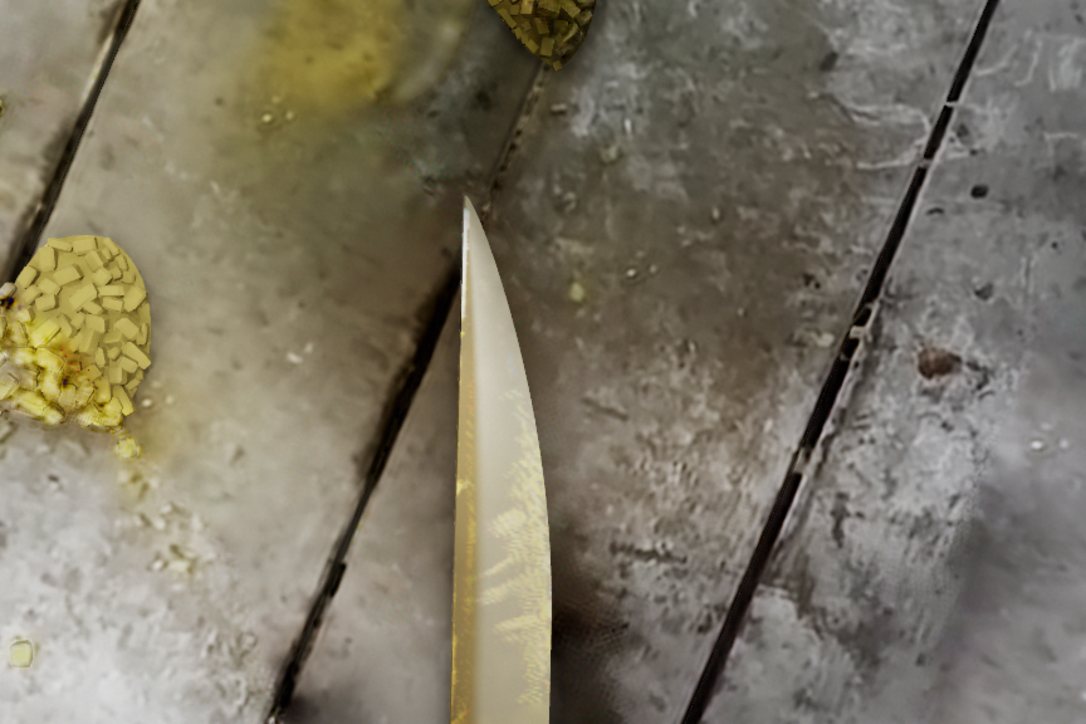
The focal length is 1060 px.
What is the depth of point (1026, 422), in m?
0.237
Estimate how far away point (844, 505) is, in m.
0.237
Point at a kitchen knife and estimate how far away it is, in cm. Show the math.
Location: (498, 431)
Endpoints: (456, 459), (541, 462)
Span in pixels = sqrt((541 - 456)^2 + (462 - 459)^2) = 85 px
True span ≈ 1.9 cm
Depth = focal length * true span / span in pixels = 1060 * 1.9 / 85 = 23.7 cm
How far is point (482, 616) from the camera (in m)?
0.233
